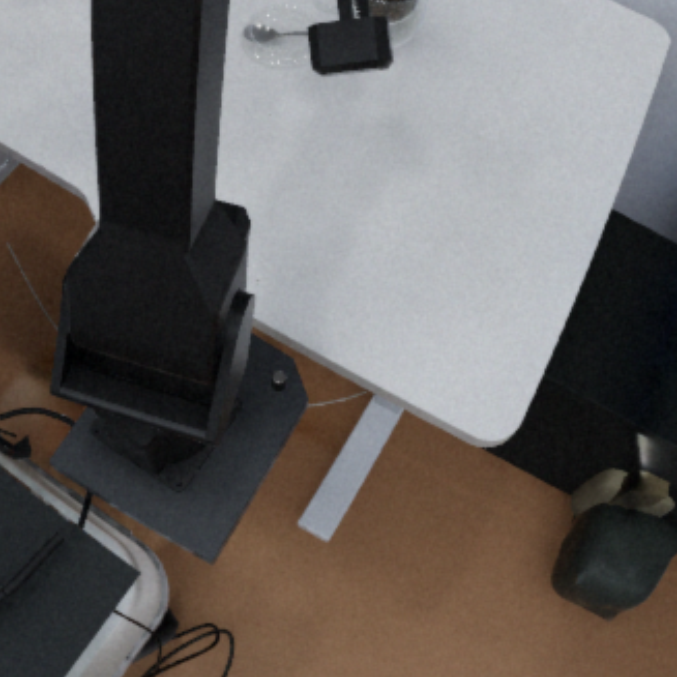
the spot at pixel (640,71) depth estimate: 846 millimeters.
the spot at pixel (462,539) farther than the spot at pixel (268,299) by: 675 millimeters.
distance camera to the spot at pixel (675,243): 1211 millimeters.
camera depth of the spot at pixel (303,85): 784 millimeters.
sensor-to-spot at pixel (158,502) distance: 425 millimeters.
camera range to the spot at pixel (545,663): 1270 millimeters.
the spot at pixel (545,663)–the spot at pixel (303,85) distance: 1028 millimeters.
